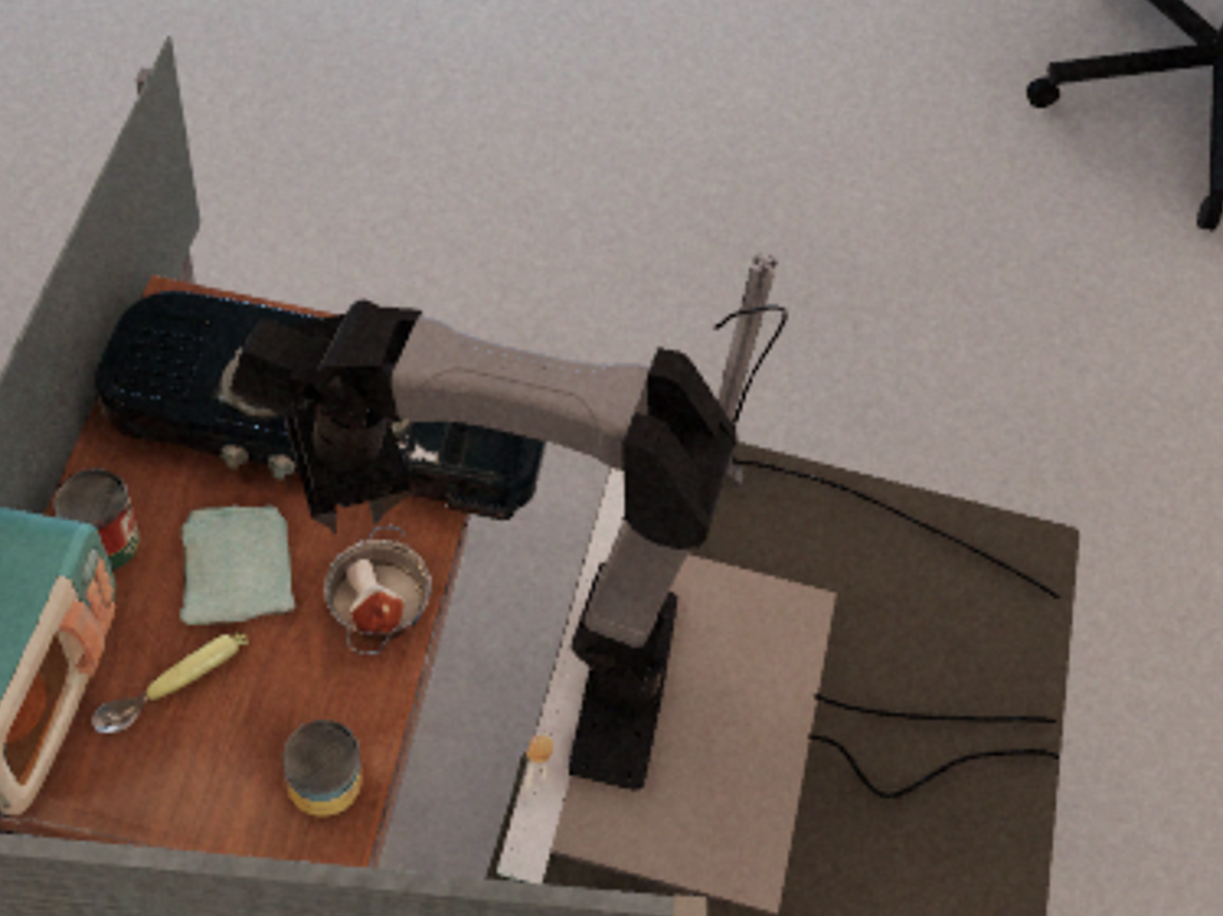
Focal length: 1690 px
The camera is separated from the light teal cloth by 1.59 meters.
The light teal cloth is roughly 0.10 meters across.
